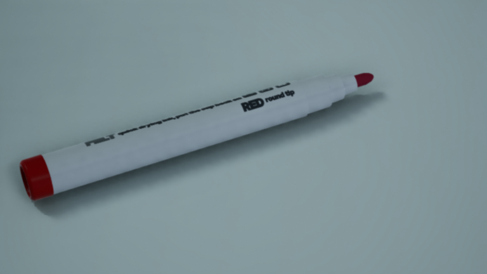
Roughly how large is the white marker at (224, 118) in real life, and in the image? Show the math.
Real size ~ 12.0 cm
Edges: (23, 182), (370, 73)
Size in the image = sqrt((370 - 23)**2 + (182 - 73)**2) = 364 px
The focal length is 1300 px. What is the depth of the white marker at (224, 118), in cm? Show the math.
Depth = focal length * real size / size in the image = 1300 * 12.0 / 364 = 42.9 cm
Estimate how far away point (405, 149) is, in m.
0.418
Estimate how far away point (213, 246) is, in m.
0.389
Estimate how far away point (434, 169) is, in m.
0.411
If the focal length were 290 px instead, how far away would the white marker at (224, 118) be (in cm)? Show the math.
Depth = focal length * real size / size in the image = 290 * 12.0 / 364 = 9.6 cm
